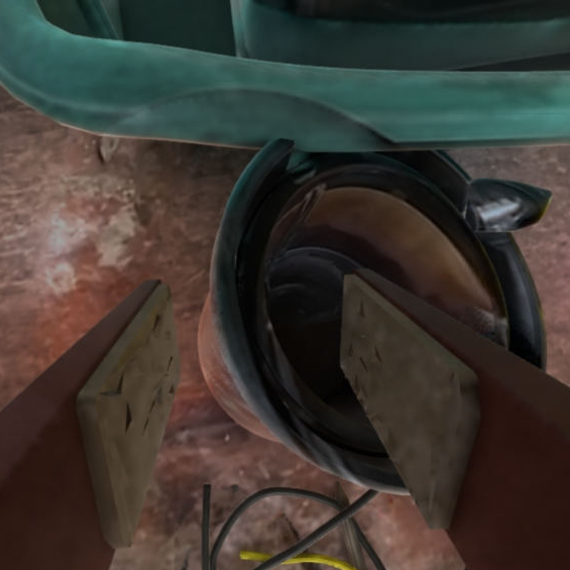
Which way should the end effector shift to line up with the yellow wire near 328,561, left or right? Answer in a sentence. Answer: For the yellow wire near 328,561, it's right.
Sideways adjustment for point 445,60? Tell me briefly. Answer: 3.5 inches right, approximately.
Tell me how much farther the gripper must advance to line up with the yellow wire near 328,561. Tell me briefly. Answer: Roughly 1.0 inches ahead of the tips.
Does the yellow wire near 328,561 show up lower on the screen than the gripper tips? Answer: Yes.
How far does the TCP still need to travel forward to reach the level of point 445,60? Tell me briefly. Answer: 4.0 inches ahead.
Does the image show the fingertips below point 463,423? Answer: No.
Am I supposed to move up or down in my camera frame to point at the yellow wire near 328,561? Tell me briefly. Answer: Needs to go down.
